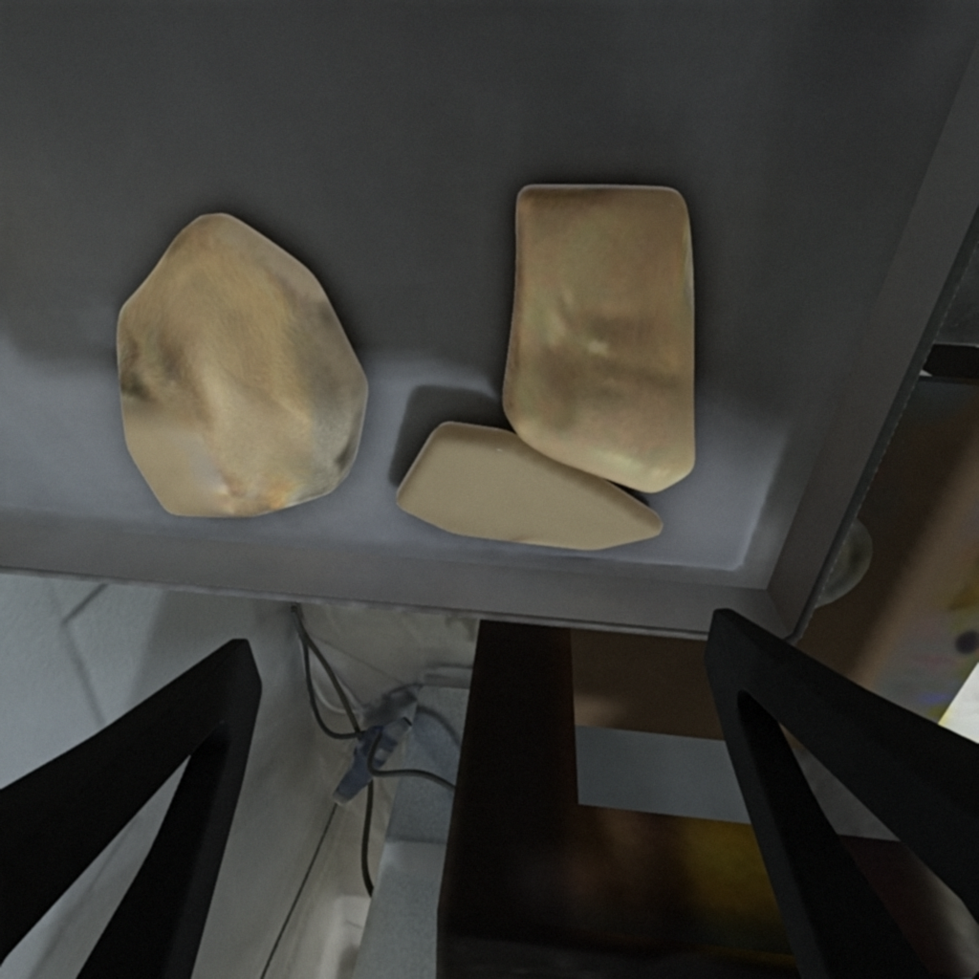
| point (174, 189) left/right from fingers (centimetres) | 7.6 left |
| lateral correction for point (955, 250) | right |
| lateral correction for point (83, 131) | left |
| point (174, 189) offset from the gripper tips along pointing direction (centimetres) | 8.4 |
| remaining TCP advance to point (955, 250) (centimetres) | 4.6 |
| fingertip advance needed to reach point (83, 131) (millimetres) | 86 |
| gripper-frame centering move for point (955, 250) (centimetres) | 10.1 right; 6.6 up |
